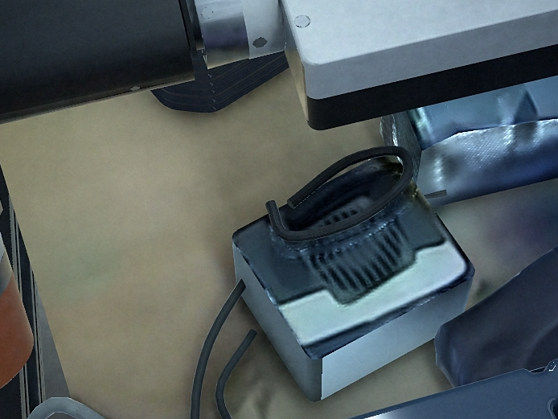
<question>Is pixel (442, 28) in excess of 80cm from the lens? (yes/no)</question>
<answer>No</answer>
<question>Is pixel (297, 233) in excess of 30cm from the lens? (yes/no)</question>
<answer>Yes</answer>
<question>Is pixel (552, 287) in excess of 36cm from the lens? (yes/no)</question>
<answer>Yes</answer>
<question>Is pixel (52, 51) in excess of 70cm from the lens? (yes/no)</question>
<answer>No</answer>
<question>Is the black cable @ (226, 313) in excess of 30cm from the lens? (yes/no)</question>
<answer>Yes</answer>
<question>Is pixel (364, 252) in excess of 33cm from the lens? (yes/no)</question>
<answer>Yes</answer>
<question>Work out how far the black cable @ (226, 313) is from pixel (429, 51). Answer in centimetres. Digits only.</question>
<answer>19.0</answer>
